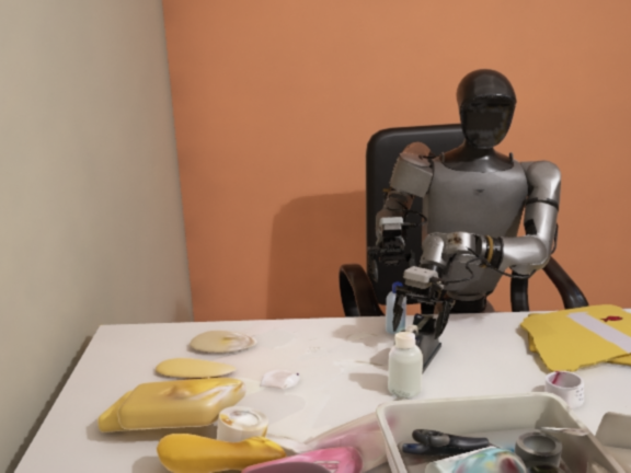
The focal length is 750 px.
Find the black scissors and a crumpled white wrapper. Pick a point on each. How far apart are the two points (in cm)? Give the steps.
Black scissors: at (449, 442), depth ≈ 110.2 cm
Crumpled white wrapper: at (289, 380), depth ≈ 139.9 cm
Gap across the image ≈ 23.4 cm
Depth gap = 139.9 - 110.2 = 29.7 cm
Total distance = √(gap across the image² + depth gap²) = √(23.4² + 29.7²) = 37.8 cm
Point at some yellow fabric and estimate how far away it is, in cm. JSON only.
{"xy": [575, 339], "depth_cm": 146.4}
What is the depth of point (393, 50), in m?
2.78
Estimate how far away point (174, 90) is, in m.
2.86
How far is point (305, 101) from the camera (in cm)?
285.3
